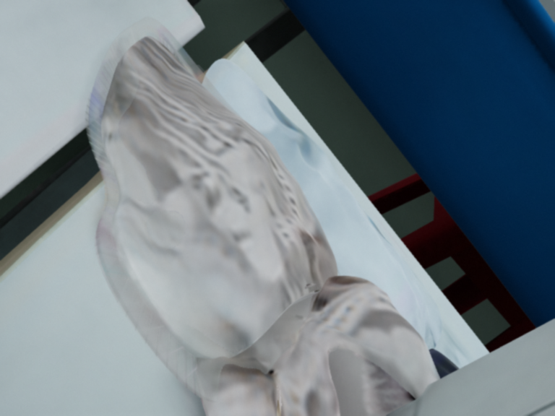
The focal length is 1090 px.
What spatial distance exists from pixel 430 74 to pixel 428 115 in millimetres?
56

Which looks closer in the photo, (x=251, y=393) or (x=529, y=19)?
(x=251, y=393)

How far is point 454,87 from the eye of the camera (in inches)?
52.24

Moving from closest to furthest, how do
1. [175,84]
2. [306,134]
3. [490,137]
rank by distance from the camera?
[175,84] → [306,134] → [490,137]

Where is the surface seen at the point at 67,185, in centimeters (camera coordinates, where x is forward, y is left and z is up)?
(38.8, 7.4, 0.8)

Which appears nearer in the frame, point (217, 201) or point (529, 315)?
point (217, 201)

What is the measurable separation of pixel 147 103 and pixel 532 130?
3.381 ft

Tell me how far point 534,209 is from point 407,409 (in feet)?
3.562

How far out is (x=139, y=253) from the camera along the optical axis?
0.305 meters

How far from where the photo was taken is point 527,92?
129.9 cm

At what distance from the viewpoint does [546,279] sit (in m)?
1.410

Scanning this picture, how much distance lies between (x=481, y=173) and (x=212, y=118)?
1047 millimetres

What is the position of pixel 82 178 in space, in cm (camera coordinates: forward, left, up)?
(39.7, 7.1, 1.1)

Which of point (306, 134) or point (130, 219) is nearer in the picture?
point (130, 219)

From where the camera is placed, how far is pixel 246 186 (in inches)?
13.50

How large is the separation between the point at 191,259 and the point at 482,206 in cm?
111.6

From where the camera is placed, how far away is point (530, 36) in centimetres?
127.5

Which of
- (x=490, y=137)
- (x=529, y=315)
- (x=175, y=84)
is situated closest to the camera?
(x=175, y=84)

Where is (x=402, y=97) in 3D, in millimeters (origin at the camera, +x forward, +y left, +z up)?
(1364, -155, 137)

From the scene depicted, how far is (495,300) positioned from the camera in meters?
2.219

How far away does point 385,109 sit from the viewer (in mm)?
1384

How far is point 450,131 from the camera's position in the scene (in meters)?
1.360

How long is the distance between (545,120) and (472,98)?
0.091 meters
